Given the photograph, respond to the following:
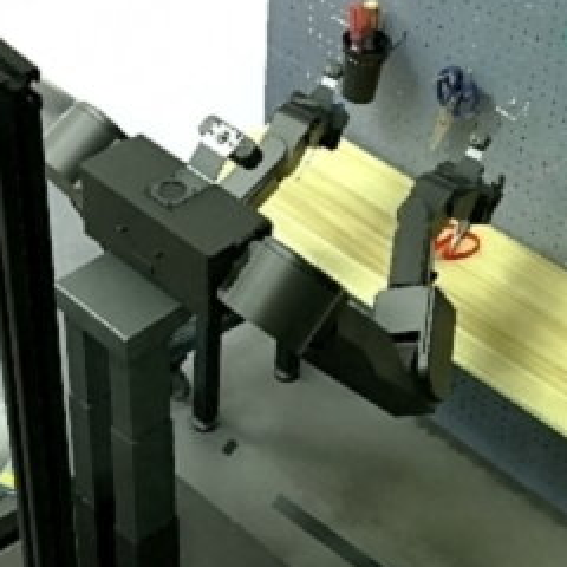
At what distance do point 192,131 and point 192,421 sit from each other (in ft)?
2.37

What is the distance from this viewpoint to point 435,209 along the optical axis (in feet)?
8.74

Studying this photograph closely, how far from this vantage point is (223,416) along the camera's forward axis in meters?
3.58

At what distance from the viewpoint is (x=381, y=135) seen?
3154 mm

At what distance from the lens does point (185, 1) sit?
3.73m

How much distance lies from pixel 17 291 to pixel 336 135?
4.862 ft

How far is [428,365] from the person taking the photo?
250.5 centimetres

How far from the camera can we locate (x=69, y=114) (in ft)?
8.02

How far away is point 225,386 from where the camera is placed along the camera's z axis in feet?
11.98

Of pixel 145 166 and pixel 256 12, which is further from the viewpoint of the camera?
pixel 256 12

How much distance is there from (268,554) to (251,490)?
0.44 metres

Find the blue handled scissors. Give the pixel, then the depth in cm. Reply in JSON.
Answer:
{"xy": [442, 121], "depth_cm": 296.3}

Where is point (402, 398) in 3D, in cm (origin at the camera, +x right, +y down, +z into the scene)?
(16.5, 15.9, 248.9)

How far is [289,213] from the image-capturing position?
10.032 ft

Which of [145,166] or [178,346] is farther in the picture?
[178,346]

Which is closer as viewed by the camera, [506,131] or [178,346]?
[506,131]

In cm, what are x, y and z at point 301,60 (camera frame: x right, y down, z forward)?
(3.2, -40.5, 322.2)

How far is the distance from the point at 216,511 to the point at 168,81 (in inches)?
47.22
